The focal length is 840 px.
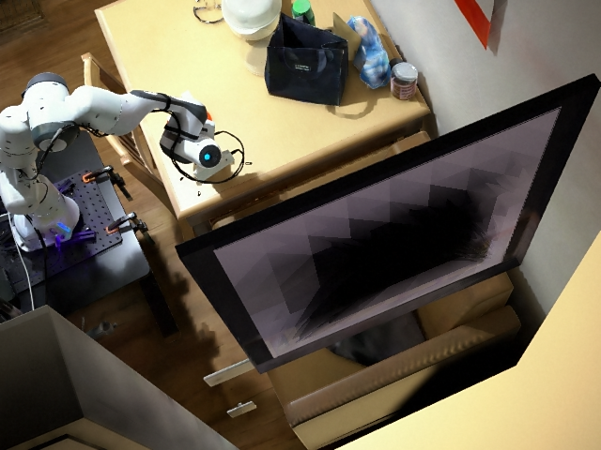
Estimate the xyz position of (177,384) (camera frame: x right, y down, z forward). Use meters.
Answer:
(-0.482, 0.630, 3.312)

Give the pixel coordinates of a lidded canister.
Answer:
[408, 88]

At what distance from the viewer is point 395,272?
1640 mm

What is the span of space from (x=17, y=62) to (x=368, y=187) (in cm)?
315.9

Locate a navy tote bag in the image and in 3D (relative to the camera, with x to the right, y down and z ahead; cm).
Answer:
(299, 70), at (-0.5, -49.8, 271.2)

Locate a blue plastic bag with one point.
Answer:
[372, 73]

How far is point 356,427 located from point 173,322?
83.5 centimetres

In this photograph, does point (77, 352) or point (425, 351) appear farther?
point (425, 351)

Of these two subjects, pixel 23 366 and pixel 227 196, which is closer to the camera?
pixel 23 366

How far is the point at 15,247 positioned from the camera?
2.735 m

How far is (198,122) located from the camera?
2.417m

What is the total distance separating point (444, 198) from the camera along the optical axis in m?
1.385

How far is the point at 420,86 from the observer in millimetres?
2840

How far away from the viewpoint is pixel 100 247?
2.733 m

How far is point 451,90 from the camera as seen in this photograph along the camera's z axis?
2529 millimetres

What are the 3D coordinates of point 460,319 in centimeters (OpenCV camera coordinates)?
(48.8, 28.8, 256.6)

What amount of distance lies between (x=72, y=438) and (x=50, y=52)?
3147 mm

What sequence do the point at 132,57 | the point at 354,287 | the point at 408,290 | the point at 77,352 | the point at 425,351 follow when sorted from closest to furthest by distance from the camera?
the point at 77,352, the point at 354,287, the point at 408,290, the point at 425,351, the point at 132,57

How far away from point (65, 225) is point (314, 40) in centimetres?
99.6

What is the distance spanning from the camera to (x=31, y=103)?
7.106ft
